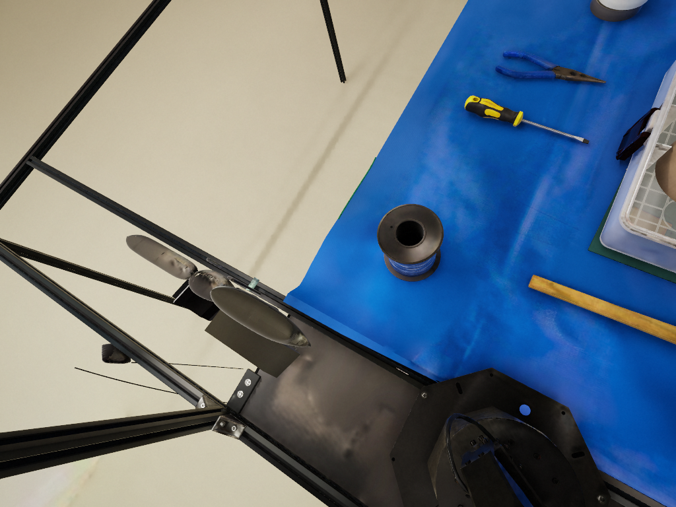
closer one? point (659, 503) / the blue-handled needle-nose pliers at (562, 72)
1) the blue-handled needle-nose pliers at (562, 72)
2) point (659, 503)
2
For my depth test, please say which of point (4, 181) and point (371, 352) is the farther object.
1) point (4, 181)
2) point (371, 352)
1
Say the depth of point (440, 428).
1) 17 centimetres
2) 40 centimetres
3) 26 centimetres
2
farther from camera: point (57, 173) or point (670, 116)?
1) point (670, 116)
2) point (57, 173)
2
Does point (142, 22) sit beyond the 120 centimetres mark from the camera?
1) Yes
2) No
2
